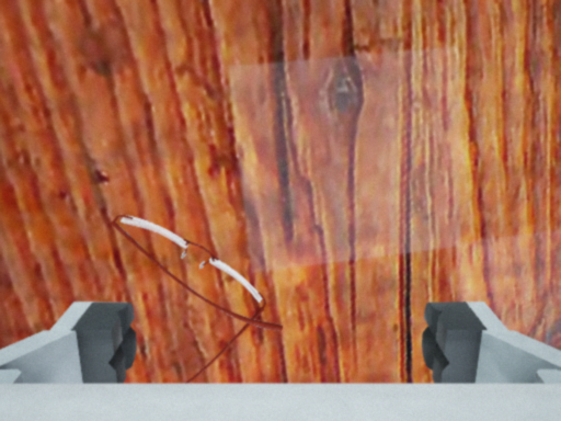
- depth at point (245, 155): 0.36 m.
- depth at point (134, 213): 0.36 m.
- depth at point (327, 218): 0.38 m.
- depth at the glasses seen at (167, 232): 0.35 m.
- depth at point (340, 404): 0.08 m.
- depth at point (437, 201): 0.39 m.
